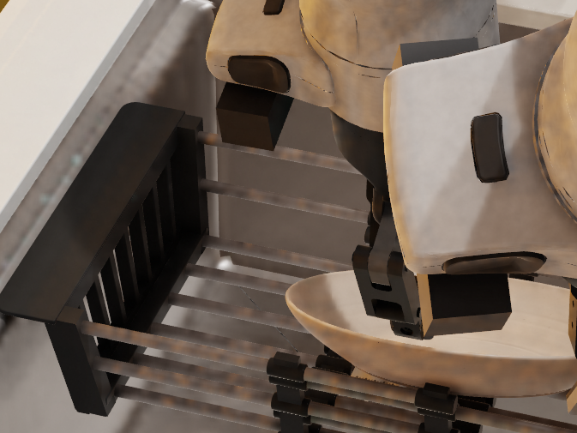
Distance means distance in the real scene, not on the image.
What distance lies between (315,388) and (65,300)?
0.145 metres

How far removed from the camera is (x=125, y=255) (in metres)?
1.893

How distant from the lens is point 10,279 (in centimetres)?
183.1

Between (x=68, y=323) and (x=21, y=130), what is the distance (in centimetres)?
13.5

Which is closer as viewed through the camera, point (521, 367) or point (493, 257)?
point (493, 257)

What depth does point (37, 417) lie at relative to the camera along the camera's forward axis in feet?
6.207

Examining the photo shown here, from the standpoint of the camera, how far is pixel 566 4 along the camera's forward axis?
198.1 cm

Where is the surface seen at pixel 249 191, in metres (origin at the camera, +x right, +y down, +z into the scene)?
(-0.022, -0.014, 1.951)

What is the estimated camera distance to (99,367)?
183.0 cm

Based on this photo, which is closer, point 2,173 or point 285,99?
point 285,99

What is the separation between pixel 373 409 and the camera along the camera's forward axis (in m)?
1.848

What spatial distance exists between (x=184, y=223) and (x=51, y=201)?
0.352 feet

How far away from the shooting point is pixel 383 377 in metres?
1.781

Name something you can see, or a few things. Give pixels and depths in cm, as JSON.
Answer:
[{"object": "dish rack", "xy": [146, 179], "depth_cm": 190.7}]

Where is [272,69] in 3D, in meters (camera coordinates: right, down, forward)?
(-0.007, -0.067, 1.530)

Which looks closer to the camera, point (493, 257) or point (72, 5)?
point (493, 257)

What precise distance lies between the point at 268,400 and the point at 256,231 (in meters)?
0.357

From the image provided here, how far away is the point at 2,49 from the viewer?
194.7 centimetres
